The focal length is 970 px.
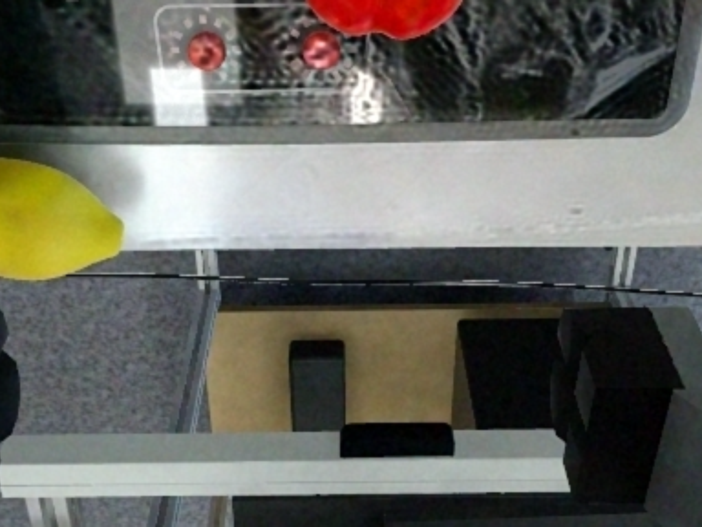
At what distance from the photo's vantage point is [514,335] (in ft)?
3.318

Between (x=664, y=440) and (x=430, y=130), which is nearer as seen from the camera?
(x=664, y=440)

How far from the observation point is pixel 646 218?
348 millimetres

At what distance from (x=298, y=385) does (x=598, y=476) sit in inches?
36.97

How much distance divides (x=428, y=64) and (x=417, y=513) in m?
0.214

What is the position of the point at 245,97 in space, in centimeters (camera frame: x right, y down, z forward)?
(-3.4, -5.4, 31.7)

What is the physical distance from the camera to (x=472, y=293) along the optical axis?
113.0 cm

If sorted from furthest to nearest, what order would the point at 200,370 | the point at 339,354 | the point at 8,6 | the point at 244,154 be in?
the point at 339,354
the point at 200,370
the point at 244,154
the point at 8,6

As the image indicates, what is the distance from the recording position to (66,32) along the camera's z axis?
0.305m

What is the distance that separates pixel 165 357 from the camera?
46.19 inches

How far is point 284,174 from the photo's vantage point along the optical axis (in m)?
0.337

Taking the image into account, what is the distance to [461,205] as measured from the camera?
344 mm

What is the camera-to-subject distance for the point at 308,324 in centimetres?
104.3

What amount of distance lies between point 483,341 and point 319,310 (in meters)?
0.176

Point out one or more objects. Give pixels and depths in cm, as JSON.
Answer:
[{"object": "yellow produce", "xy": [63, 224], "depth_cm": 30.9}]

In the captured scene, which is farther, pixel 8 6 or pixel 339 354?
pixel 339 354

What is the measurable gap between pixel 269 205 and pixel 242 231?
0.57 inches

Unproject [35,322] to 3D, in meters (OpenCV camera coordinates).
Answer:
(-0.373, 0.070, 1.144)
